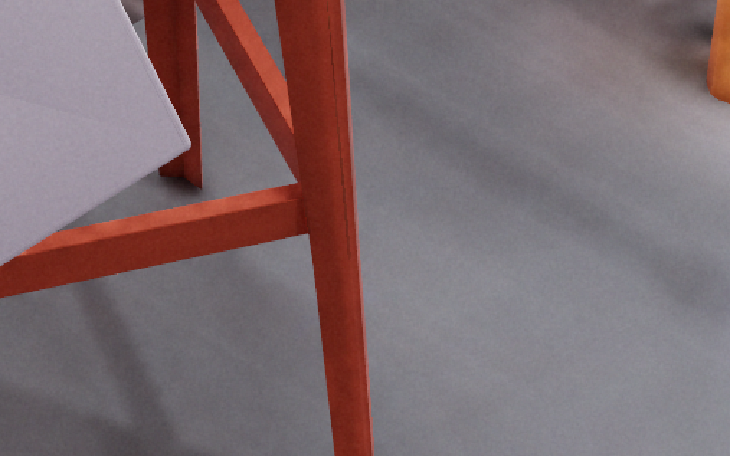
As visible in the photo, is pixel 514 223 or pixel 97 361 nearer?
pixel 97 361

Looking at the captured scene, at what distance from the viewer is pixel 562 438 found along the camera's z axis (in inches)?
67.06

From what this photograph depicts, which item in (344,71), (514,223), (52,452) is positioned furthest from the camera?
(514,223)

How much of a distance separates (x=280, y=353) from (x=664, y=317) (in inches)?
9.28

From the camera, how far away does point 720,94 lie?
195.1cm

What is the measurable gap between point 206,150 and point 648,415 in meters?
0.349

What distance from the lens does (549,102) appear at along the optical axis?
194.2cm

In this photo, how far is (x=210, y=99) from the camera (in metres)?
1.924

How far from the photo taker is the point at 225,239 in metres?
1.488

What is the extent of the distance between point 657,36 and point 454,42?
0.457 ft

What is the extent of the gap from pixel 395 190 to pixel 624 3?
0.870 feet

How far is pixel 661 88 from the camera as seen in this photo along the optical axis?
1961 mm

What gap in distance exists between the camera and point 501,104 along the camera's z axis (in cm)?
193.8

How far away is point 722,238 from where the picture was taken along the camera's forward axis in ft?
6.061

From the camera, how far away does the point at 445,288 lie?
179.6cm

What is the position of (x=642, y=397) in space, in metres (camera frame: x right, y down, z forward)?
(0.163, 0.099, 1.733)

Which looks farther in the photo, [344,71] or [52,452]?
[52,452]

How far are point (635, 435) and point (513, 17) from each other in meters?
0.405

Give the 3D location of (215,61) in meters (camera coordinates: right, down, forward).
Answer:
(-0.099, -0.110, 1.956)

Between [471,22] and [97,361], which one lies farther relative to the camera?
[471,22]

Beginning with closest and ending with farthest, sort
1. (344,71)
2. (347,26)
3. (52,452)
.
(344,71) → (52,452) → (347,26)

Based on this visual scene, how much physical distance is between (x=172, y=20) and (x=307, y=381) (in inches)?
9.07

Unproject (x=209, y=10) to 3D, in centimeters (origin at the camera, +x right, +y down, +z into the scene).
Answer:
(-8.6, -12.0, 162.9)
